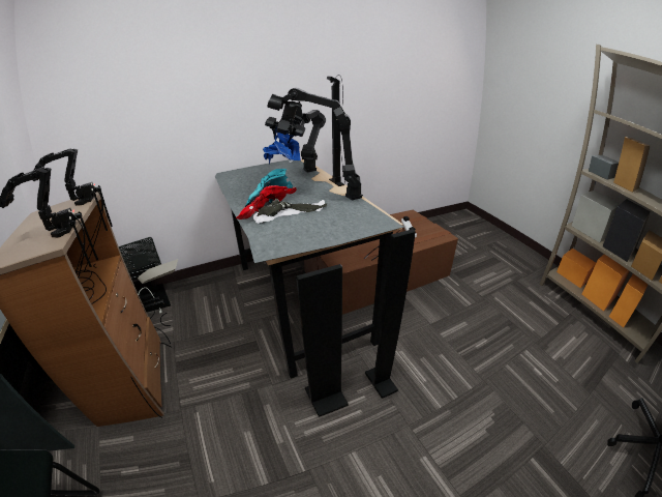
From where this photo was taken, how far away is the black panel seen at column 325, row 346? Give it in m. Reply in plain English.
I'd say 1.20 meters.
The blue shirt seen at column 280, row 147 or pixel column 424, row 97: which one is farther away from the camera? Reply in plain English.
I'd go with pixel column 424, row 97.
Quick sanity check: the wooden furniture seen at column 134, row 353 more than 0.5 meters out from the camera? Reply YES or NO.
YES
Depth of pixel column 136, row 22 from the viewer? Give it in m. Reply in plain English.
I'd estimate 1.27 meters.
What's the camera's distance to pixel column 7, row 135? Give it in m. Reply in plain English.
Approximately 1.00 meters.
From the black panel seen at column 325, row 346, how far is pixel column 7, row 135? Give it in m. Reply in plain English.
About 2.06 meters.
